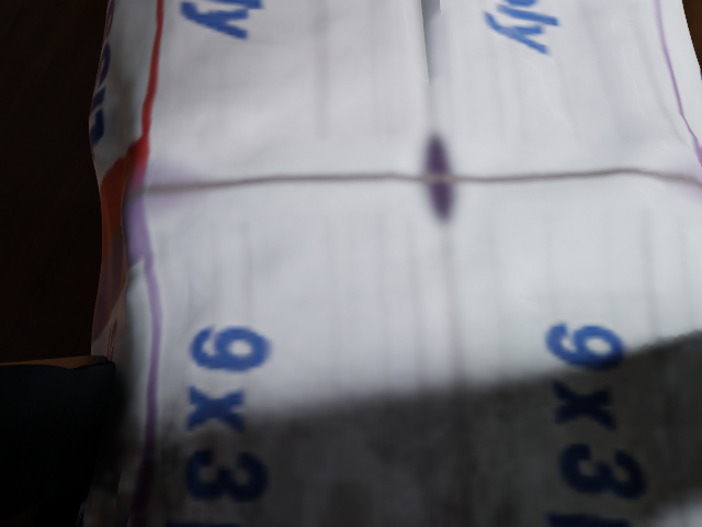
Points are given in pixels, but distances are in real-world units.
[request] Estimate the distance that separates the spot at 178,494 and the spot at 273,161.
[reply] Roughly 1.2in in a straight line.
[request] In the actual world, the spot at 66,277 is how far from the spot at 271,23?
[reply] Roughly 4.2in in a straight line.
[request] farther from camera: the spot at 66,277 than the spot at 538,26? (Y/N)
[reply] Y
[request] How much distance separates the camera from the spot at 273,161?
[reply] Its depth is about 3.3in.
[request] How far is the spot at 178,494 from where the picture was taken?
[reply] Estimated at 2.7in.
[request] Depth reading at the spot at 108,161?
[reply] Around 3.6in.
